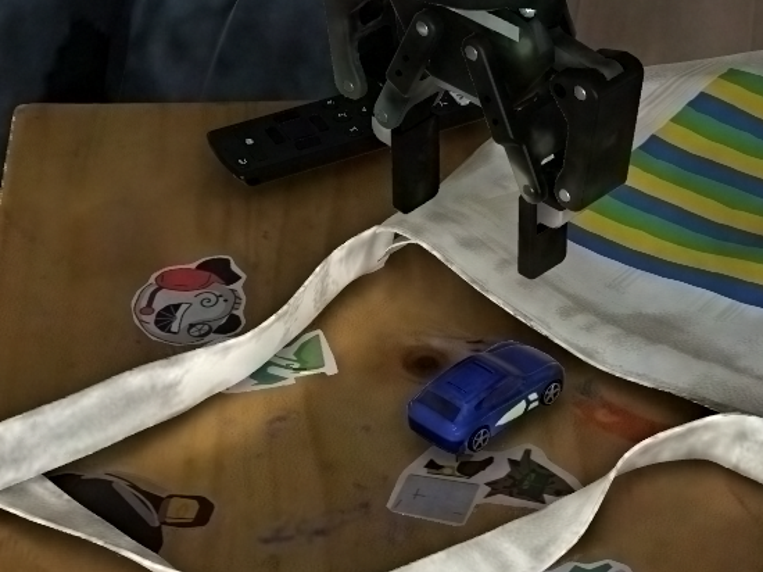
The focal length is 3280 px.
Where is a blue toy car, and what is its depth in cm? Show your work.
Pixel: (502, 388)
Edges: (461, 359), (505, 427)
Apparent size = sqrt((505 - 461)^2 + (427 - 359)^2) = 81 px
Actual size: about 3.2 cm
Depth = focal length * actual size / apparent size = 3280 * 3.2 / 81 = 129.6 cm
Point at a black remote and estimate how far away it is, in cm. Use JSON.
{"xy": [286, 156], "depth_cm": 144.6}
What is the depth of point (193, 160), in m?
1.47
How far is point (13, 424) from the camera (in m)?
1.27
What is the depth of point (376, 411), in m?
1.32
